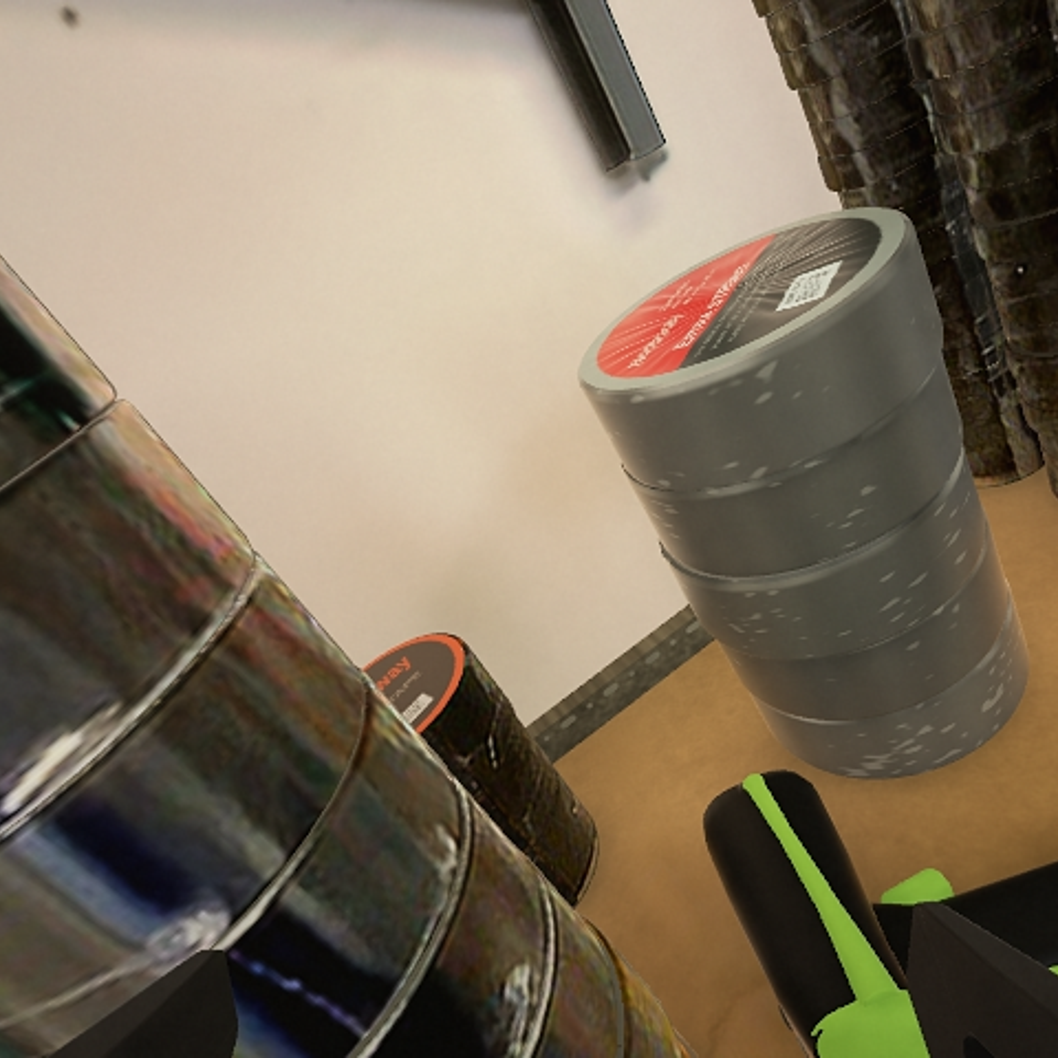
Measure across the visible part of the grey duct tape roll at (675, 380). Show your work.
True size ≈ 13.7 cm
Edge pixels: (606, 435), (927, 275)
Size in pixels = √((927 - 606)² + (435 - 275)²) = 359 px
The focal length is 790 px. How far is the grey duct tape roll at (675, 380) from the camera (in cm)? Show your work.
Distance from the camera = focal length × true size / size in pixels = 790 × 13.7 / 359 = 30.1 cm
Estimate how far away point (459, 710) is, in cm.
37.9
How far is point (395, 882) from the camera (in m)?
0.200
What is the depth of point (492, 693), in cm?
40.7
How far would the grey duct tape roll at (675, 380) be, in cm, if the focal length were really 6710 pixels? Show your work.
Distance from the camera = focal length × true size / size in pixels = 6710 × 13.7 / 359 = 256.1 cm
